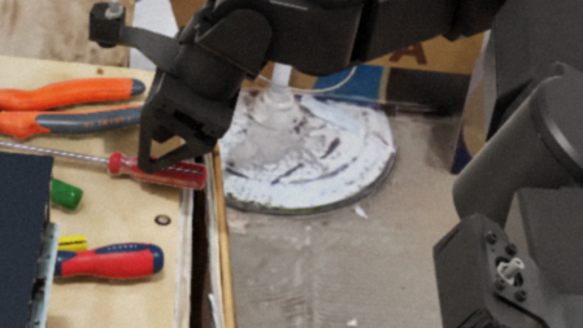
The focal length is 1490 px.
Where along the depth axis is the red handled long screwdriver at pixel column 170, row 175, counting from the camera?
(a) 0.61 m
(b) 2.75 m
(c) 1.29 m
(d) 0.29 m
(c)

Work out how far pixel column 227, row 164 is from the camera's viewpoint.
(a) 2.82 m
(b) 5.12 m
(a)

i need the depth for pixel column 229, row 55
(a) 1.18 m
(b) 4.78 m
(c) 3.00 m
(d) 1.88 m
(a)

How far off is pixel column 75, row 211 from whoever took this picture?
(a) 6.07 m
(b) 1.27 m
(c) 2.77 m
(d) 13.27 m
(b)

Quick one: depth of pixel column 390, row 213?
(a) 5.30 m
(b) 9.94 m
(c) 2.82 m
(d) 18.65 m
(c)

